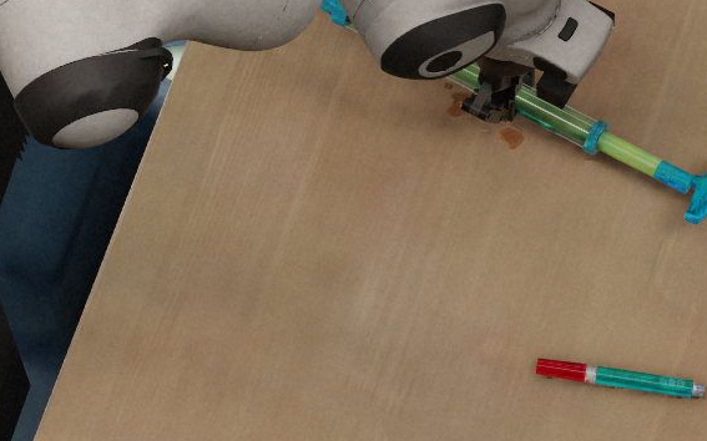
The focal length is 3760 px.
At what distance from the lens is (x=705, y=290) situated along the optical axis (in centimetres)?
333.5

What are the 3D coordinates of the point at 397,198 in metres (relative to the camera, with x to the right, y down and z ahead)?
(0.039, -0.020, 3.381)

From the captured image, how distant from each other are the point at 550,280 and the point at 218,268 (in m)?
0.30

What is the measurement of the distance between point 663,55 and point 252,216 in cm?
40.3

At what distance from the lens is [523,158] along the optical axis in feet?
11.12

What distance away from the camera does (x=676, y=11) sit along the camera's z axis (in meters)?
3.44

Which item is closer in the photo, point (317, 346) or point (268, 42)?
point (268, 42)

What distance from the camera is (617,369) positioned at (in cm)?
329.7

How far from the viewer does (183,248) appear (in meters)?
3.37

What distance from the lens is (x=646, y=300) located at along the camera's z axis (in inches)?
131.26

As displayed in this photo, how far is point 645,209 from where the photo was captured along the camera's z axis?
3.37 m

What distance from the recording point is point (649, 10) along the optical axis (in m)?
3.44

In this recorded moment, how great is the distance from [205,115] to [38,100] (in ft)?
2.20

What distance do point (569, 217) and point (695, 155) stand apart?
0.13 m

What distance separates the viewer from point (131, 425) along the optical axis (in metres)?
3.31

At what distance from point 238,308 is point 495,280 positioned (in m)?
0.23

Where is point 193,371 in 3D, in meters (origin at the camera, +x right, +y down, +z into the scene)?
(-0.141, 0.134, 3.326)

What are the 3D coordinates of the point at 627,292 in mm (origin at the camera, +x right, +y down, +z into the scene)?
(244, 64, 3338)

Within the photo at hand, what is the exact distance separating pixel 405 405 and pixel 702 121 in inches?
14.97

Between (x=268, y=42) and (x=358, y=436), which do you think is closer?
(x=268, y=42)
